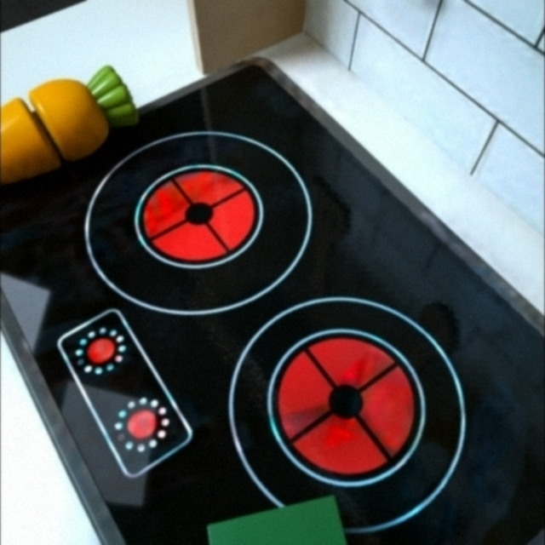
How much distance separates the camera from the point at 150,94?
0.300 metres

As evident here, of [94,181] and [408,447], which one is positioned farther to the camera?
[94,181]

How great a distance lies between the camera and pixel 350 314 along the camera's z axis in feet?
0.737

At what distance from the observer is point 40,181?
10.34 inches

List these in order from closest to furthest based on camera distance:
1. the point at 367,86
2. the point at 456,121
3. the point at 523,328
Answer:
the point at 523,328 < the point at 456,121 < the point at 367,86

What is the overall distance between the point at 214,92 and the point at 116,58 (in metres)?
0.072

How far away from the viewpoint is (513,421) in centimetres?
20.1

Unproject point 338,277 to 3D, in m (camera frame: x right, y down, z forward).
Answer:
(0.030, 0.002, 0.234)

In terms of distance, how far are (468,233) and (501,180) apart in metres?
0.031

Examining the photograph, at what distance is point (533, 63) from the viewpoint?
0.684 feet

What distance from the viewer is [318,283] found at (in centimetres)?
23.2

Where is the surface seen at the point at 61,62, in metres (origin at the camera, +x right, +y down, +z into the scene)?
(-0.128, -0.127, 0.315)

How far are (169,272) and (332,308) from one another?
75 millimetres

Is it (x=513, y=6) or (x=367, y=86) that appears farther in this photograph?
(x=367, y=86)

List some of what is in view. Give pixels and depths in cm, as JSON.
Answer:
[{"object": "toy carrot", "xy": [75, 134], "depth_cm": 24.5}]

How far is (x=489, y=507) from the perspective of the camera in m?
0.186

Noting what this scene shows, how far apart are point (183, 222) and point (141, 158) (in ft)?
0.157

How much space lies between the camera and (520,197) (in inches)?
9.77
